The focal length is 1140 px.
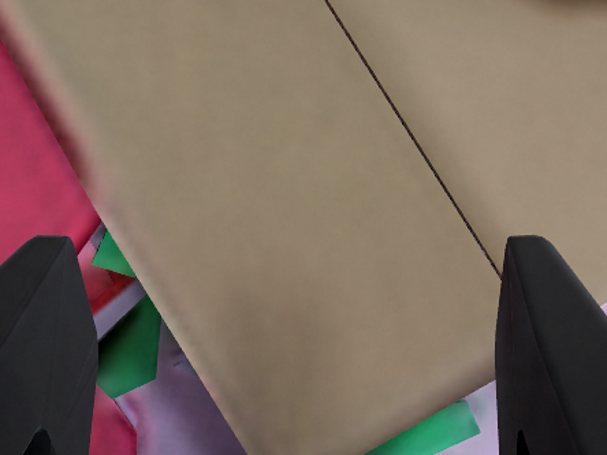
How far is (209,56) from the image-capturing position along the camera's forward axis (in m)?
0.211

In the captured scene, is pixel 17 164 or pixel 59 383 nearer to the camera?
pixel 59 383

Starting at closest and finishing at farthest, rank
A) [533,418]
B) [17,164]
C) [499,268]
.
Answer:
[533,418], [17,164], [499,268]

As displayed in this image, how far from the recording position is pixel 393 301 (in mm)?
224

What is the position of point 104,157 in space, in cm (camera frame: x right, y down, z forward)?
(-3.4, -1.2, 19.9)

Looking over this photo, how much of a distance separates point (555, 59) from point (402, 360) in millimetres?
72

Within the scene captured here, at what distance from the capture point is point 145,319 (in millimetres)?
228

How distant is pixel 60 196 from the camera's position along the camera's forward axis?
0.220m

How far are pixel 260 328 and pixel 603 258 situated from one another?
0.274 ft

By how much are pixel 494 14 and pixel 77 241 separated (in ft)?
0.314

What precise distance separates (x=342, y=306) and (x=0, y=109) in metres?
0.074

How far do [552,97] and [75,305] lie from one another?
167 millimetres

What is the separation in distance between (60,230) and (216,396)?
46 millimetres

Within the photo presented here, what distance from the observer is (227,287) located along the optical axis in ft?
0.677

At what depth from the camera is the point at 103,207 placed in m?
0.198

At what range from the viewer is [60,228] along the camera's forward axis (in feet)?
0.723

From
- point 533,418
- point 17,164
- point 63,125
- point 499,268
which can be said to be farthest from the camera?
point 499,268

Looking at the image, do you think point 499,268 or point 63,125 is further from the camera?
point 499,268

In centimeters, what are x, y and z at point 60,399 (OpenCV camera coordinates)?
(-1.8, 1.3, 8.7)

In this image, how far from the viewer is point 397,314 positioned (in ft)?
0.735

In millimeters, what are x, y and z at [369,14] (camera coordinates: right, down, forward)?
(13, -42, 226)

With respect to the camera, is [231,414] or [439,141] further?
[439,141]

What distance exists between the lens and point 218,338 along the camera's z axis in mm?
204
